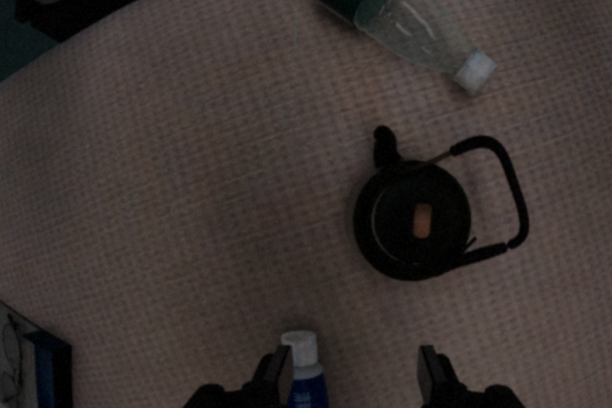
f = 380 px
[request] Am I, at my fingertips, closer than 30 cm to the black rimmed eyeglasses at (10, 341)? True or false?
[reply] False
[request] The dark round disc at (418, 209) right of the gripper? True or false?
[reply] True
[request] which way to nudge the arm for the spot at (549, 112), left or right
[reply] right
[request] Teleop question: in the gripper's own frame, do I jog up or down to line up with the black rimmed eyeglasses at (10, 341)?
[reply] down
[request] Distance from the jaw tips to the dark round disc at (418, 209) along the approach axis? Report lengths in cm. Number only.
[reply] 6.6
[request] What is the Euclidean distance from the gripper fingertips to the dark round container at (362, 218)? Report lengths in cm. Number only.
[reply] 10.2
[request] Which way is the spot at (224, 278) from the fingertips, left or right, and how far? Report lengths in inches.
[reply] left: 4.5
